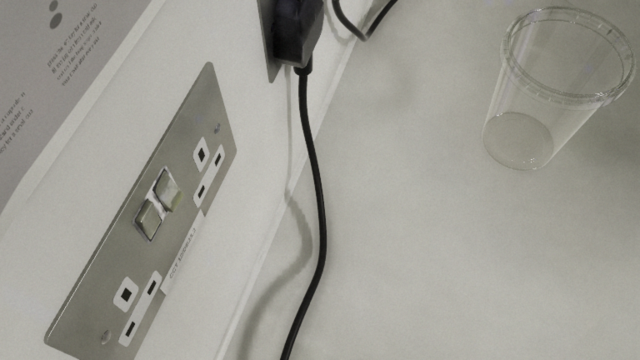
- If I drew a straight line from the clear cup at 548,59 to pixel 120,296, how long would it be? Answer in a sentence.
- A string stretched from the clear cup at 548,59 to pixel 120,296 would measure 17 inches.
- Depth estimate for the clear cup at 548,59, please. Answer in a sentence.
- The camera sees the clear cup at 548,59 at a depth of 19 inches.
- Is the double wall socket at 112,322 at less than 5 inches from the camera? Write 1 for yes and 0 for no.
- 0
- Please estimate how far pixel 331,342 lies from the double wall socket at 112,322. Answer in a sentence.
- The direct distance between pixel 331,342 and the double wall socket at 112,322 works out to 9 inches.
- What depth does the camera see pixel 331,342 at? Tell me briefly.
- From the lens, pixel 331,342 is about 17 inches away.
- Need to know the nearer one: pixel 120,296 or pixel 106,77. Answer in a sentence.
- Comparing pixel 120,296 and pixel 106,77, the smaller distance from the camera belongs to pixel 106,77.
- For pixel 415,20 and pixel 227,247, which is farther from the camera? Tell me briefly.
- For pixel 415,20 versus pixel 227,247, the deeper object is pixel 415,20.
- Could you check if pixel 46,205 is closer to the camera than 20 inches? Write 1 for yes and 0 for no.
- 1
